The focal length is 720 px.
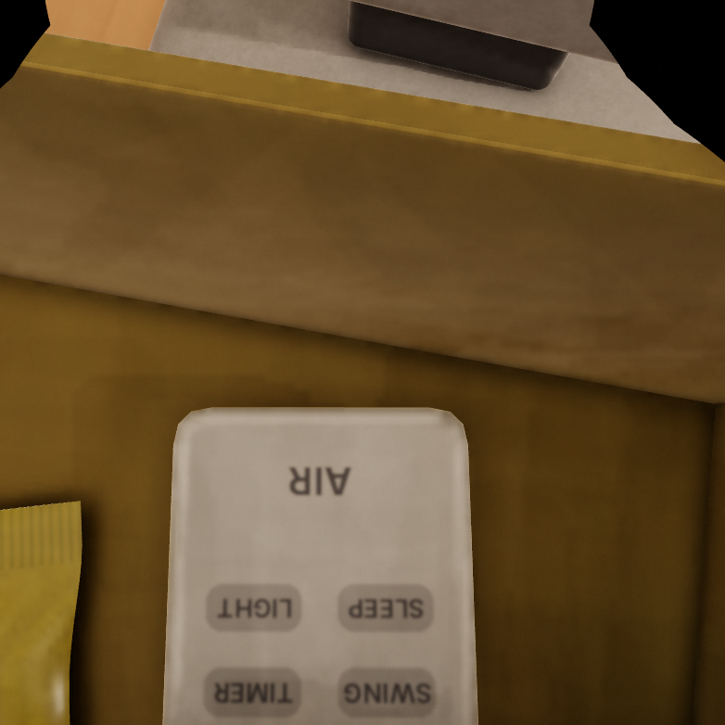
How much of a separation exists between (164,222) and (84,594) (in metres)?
0.098

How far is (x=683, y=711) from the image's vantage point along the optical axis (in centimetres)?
16.4

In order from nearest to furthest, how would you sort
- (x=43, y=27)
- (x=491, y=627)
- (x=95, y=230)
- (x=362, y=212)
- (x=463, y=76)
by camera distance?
(x=43, y=27), (x=362, y=212), (x=95, y=230), (x=491, y=627), (x=463, y=76)

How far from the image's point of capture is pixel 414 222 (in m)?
0.082

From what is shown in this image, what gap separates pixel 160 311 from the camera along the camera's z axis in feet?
0.549

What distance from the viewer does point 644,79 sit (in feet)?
0.052

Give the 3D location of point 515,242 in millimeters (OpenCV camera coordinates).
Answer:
(17, -14, 83)

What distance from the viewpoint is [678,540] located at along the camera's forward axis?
16.8 cm

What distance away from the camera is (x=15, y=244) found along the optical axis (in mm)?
129

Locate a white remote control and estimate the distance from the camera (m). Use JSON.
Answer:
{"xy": [328, 556], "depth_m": 0.112}

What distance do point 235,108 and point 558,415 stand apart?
12.8 centimetres

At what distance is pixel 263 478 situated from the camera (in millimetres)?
113

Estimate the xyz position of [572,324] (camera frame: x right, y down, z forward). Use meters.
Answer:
(0.034, -0.006, 0.118)

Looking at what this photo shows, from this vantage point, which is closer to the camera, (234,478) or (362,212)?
(362,212)

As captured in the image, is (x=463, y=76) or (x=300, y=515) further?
(x=463, y=76)

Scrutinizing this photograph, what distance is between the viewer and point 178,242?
108mm

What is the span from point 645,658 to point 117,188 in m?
0.146

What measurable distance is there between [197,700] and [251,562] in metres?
0.021
